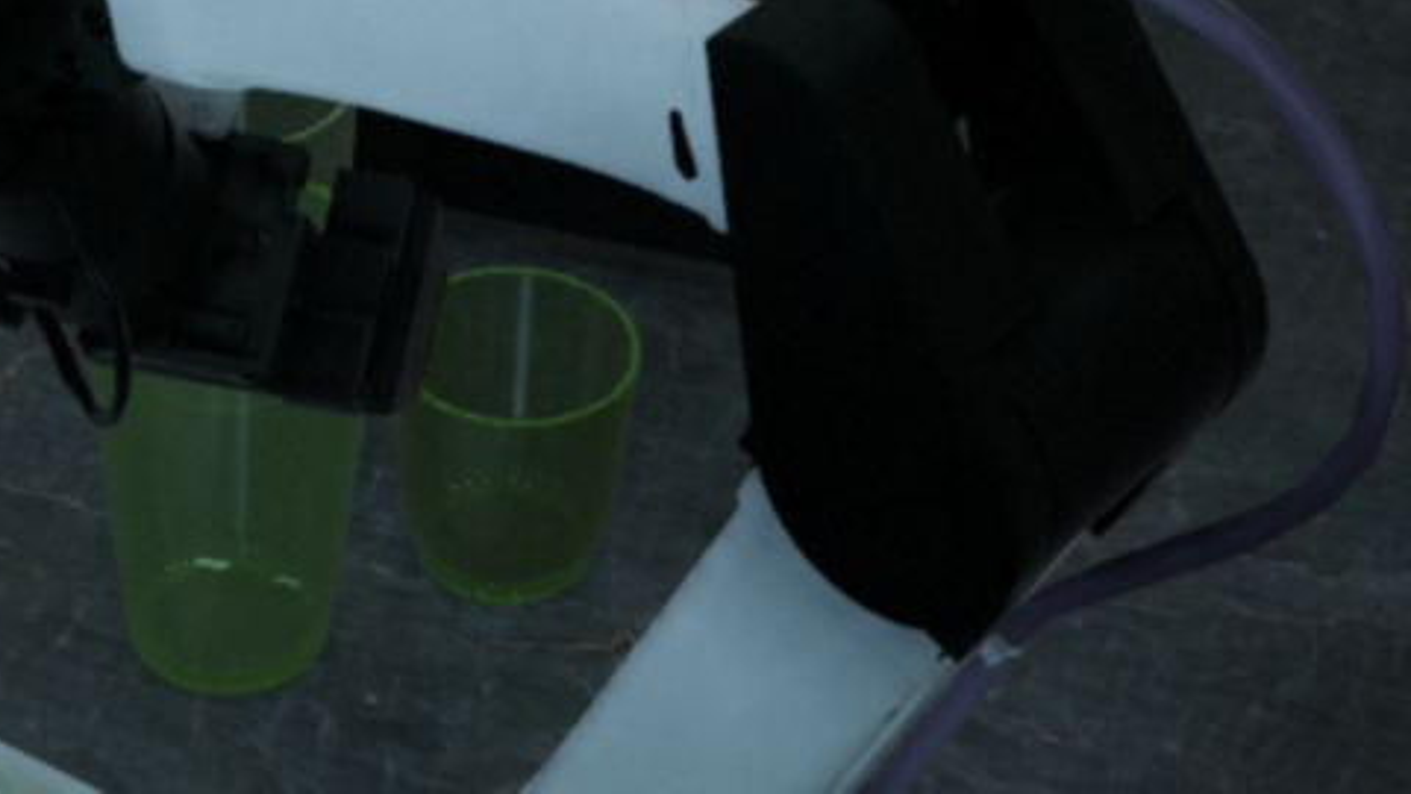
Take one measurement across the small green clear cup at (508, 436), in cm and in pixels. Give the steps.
Actual span ≈ 10.0 cm
Edges: (479, 599), (538, 271)
Span in the image = √((538 - 479)² + (599 - 271)²) = 333 px
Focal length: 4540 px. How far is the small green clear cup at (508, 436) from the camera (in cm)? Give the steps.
Distance from the camera = focal length · actual span / span in the image = 4540 · 10.0 / 333 = 136.3 cm
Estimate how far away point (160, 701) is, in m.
1.323
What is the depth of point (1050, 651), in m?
1.356
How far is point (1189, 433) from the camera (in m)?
0.897
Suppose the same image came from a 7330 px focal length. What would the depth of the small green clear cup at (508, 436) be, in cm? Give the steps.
Distance from the camera = focal length · actual span / span in the image = 7330 · 10.0 / 333 = 220.1 cm
